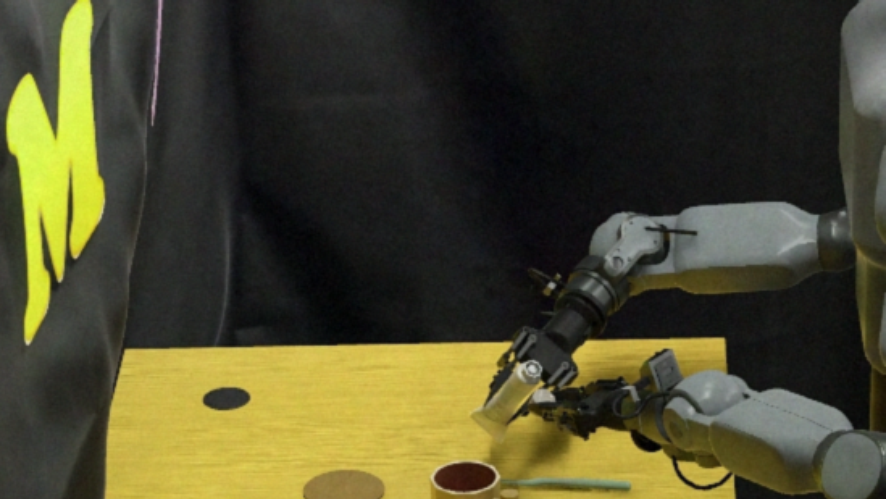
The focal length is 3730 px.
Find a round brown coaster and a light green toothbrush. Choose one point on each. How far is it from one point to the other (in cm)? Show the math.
Round brown coaster: pixel (360, 496), depth ~ 458.3 cm
Light green toothbrush: pixel (536, 482), depth ~ 458.4 cm
Offset across the image ~ 21.7 cm
Depth offset = 458.4 - 458.3 = 0.1 cm
Total distance = sqrt(offset across the image**2 + depth offset**2) = sqrt(21.7**2 + 0.1**2) = 21.7 cm
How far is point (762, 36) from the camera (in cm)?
530.1
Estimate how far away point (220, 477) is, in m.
4.650
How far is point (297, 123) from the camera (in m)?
5.239
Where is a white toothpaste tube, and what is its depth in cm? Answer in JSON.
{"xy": [518, 386], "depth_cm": 448.2}
